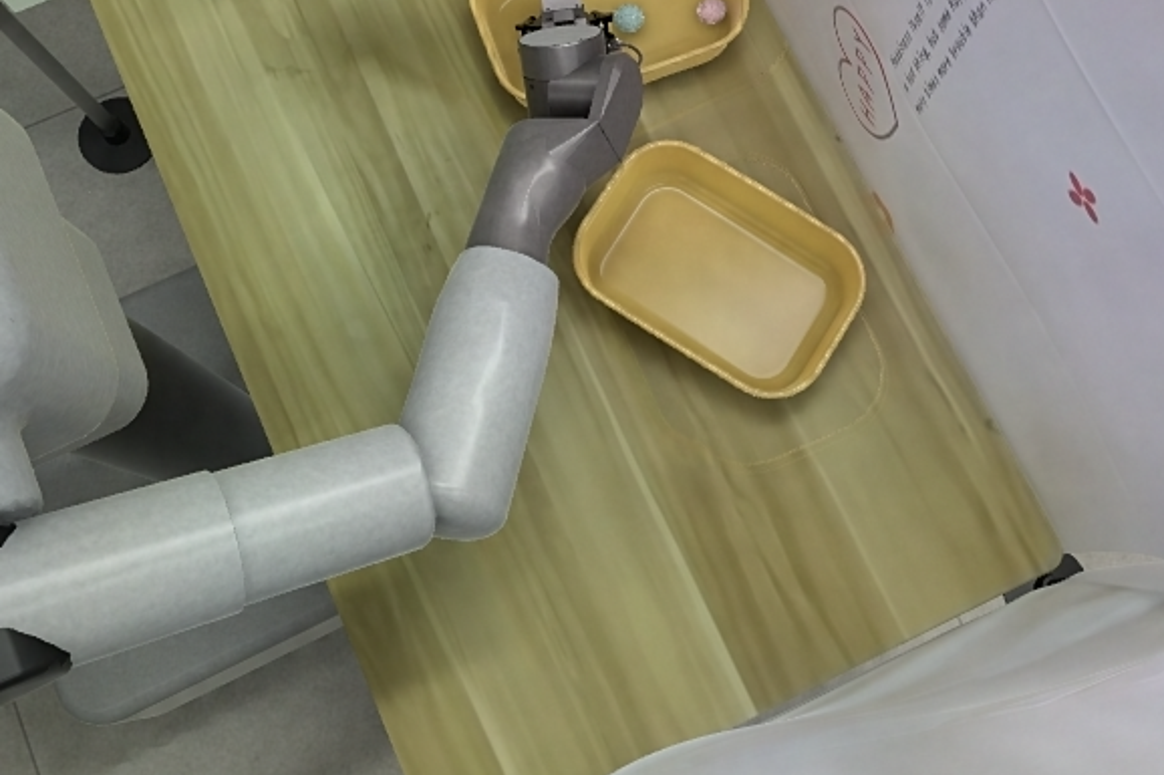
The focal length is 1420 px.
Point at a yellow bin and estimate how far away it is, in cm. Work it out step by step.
Location: (693, 218)
Endpoints: (601, 193), (839, 342)
Size in pixels = √((839 - 601)² + (342 - 193)²) = 281 px
Physical size ≈ 25.1 cm
Distance = focal length · physical size / size in pixels = 1420 · 25.1 / 281 = 126.8 cm
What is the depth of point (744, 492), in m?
1.272
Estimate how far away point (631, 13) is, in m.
1.368
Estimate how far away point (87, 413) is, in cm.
93.4
